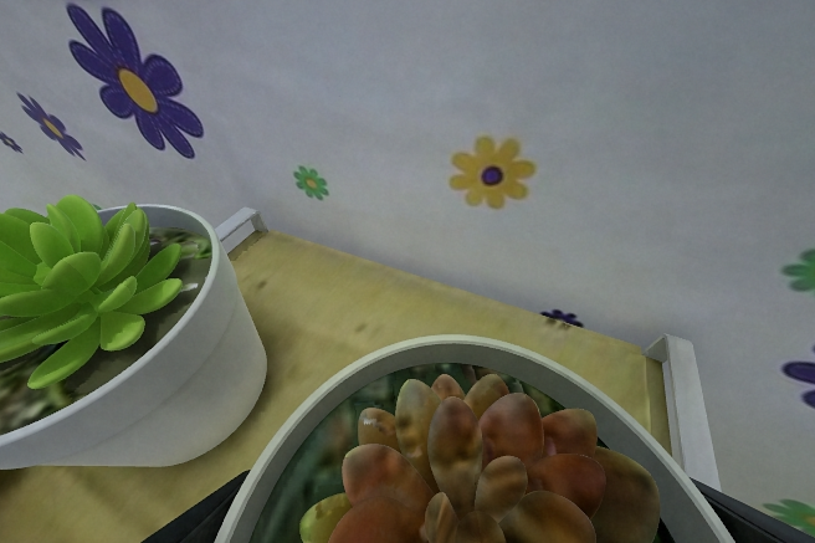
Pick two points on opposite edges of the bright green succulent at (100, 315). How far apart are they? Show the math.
True size ≈ 8.3 cm
Opposite edges: (100, 209), (100, 465)
Size in the image = 465 - 209 = 256 px
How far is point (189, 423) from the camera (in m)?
0.115
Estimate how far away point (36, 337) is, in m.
0.078
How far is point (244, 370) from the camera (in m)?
0.135
